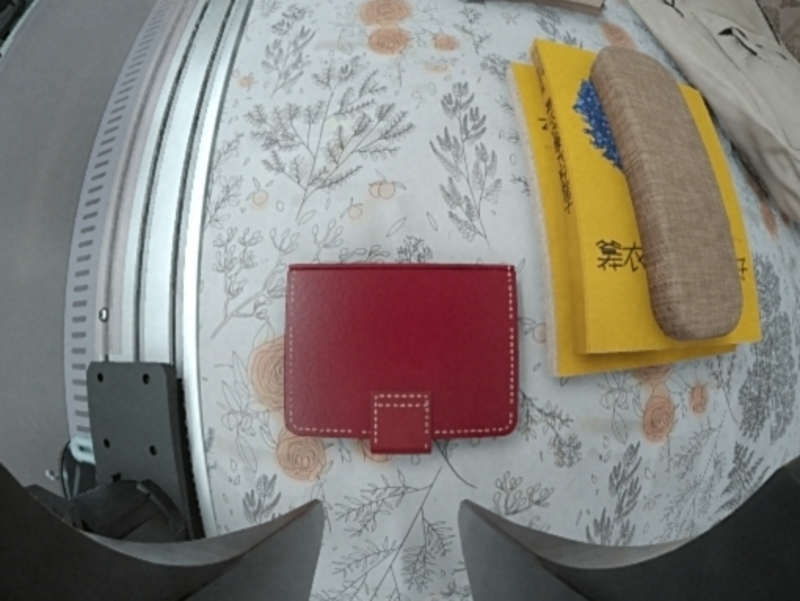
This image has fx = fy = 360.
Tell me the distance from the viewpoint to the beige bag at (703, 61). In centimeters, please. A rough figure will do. Around 16 cm
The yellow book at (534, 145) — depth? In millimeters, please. Around 168 mm
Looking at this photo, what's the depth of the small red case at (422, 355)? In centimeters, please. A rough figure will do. Around 15 cm
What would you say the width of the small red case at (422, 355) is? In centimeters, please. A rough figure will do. Around 11 cm
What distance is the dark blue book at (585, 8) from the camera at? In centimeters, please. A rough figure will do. Around 19 cm
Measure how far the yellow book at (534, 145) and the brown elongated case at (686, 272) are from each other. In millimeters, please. Around 102 mm
